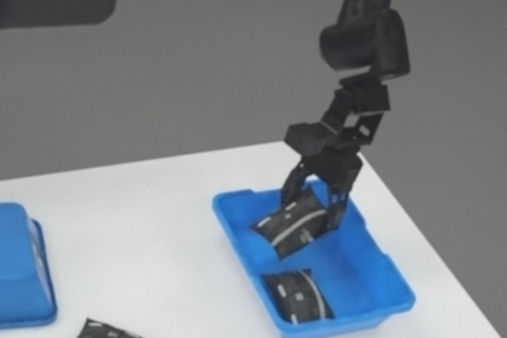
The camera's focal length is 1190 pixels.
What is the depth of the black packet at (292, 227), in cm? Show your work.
Physical size ~ 8.0 cm
Endpoints: (279, 207), (306, 246)
Size in the image = sqrt((306 - 279)**2 + (246 - 207)**2) = 47 px
Distance from the camera = focal length * physical size / size in the image = 1190 * 8.0 / 47 = 202.6 cm
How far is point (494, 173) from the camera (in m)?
3.508
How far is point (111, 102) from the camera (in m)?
3.493
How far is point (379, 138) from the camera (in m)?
3.554
